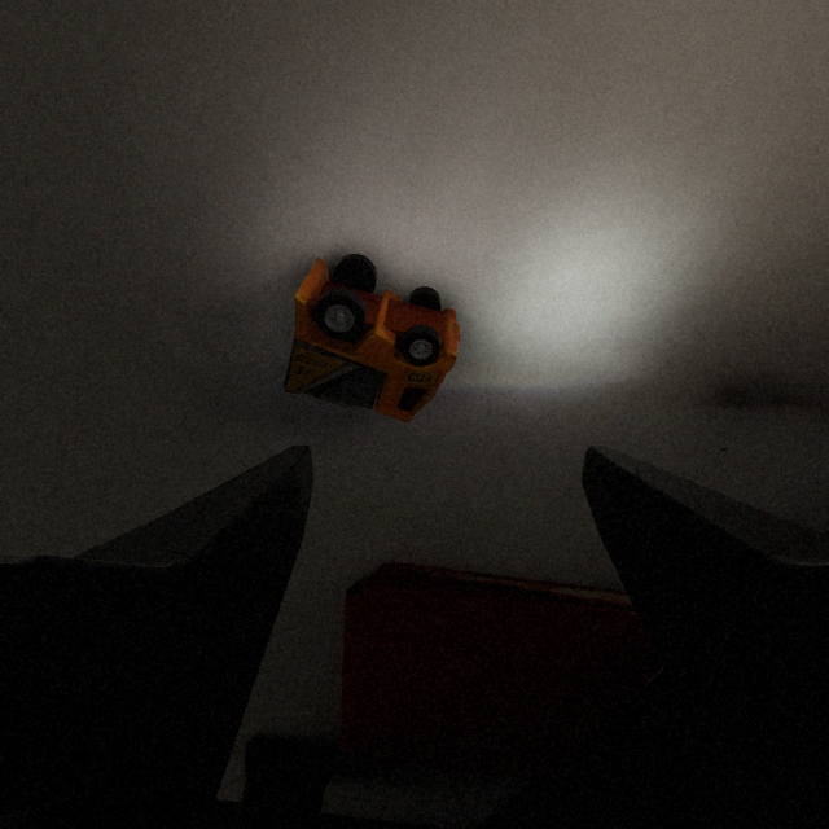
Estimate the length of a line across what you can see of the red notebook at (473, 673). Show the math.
Actual size ≈ 16.2 cm
Edges: (342, 668), (648, 680)
Size in the image = √((648 − 342)² + (680 − 668)²) = 306 px
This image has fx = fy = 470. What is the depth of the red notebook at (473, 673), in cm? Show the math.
Distance = focal length × actual size ÷ size in the image = 470 × 16.2 ÷ 306 = 24.9 cm
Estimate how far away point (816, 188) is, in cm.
11.9
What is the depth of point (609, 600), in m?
0.218
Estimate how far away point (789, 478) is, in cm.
17.7
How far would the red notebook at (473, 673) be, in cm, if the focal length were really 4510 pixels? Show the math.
Distance = focal length × actual size ÷ size in the image = 4510 × 16.2 ÷ 306 = 238.8 cm
